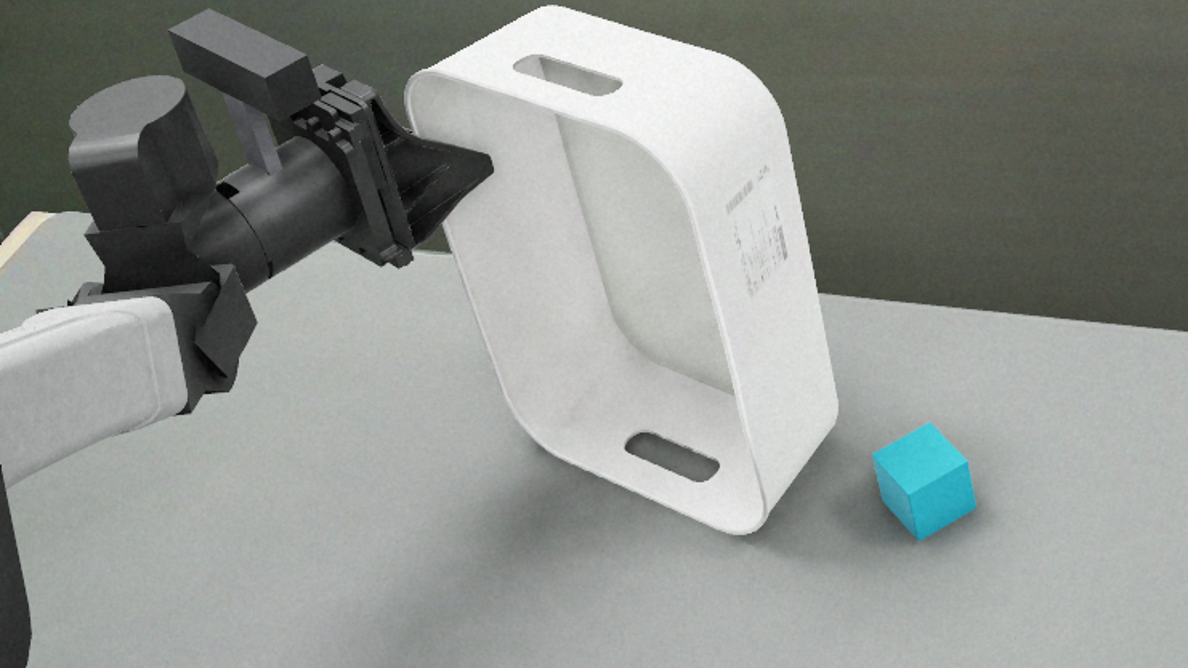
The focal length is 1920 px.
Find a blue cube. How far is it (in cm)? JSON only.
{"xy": [914, 471], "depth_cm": 106.6}
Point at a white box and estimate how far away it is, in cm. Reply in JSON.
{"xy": [624, 140], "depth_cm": 110.4}
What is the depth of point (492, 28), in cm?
207.6
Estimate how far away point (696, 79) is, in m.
0.98
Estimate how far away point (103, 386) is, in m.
0.83
